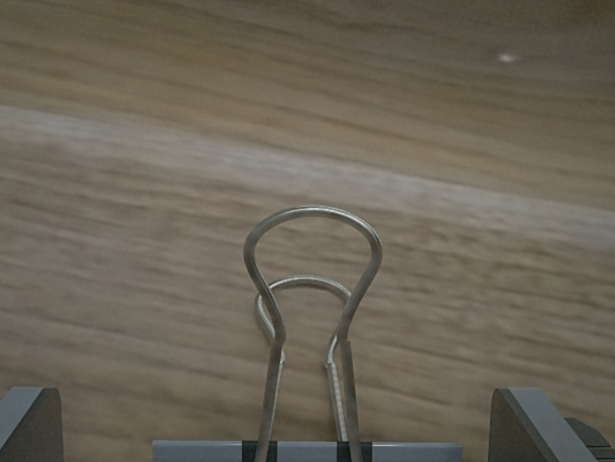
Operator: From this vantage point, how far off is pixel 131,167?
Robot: 21.8 cm.
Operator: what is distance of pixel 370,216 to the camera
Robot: 21.1 cm.
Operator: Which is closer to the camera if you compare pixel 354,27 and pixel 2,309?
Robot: Pixel 2,309.
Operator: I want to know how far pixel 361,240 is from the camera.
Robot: 20.7 cm.
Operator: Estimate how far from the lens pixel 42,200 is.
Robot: 21.2 cm.
